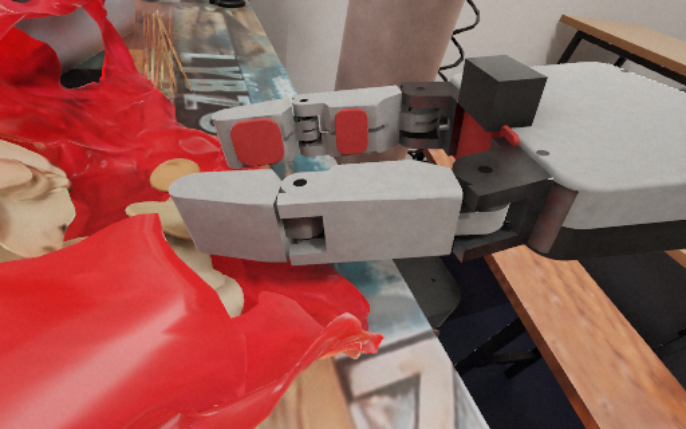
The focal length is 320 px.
**Question:** Of the point at x=307, y=292 and the point at x=300, y=63, which sits deeper in the scene? Answer in JSON.
**Answer:** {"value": "point at x=300, y=63"}

**Question:** Depth reading at the point at x=320, y=287, in inches? Answer in JSON.
**Answer:** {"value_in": 7.9}

**Question:** What's the distance from my viewpoint to the point at x=351, y=413, in inches? Answer in JSON.
**Answer:** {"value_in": 6.2}

**Question:** Is the point at x=622, y=90 more remote from the camera than the point at x=298, y=319? Answer in JSON.
**Answer:** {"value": true}

**Question:** How distant is the point at x=320, y=287 from the point at x=307, y=292, in inches? Answer in JSON.
**Answer:** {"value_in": 0.4}

**Question:** At what distance from the camera does the point at x=107, y=300 appear, in inches? Answer in JSON.
**Answer:** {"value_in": 2.8}

